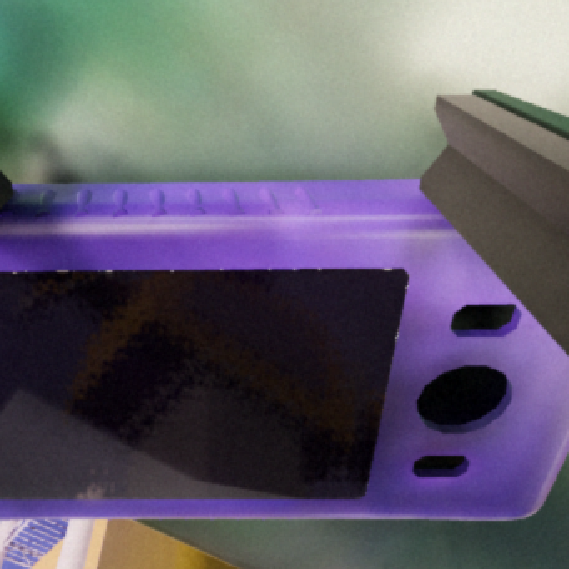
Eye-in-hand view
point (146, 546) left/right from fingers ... Left: 2.4 inches.
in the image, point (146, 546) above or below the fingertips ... Below.
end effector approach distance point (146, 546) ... 4.1 inches.
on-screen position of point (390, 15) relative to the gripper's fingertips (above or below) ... Above.
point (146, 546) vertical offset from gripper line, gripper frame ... Down: 13.9 inches.
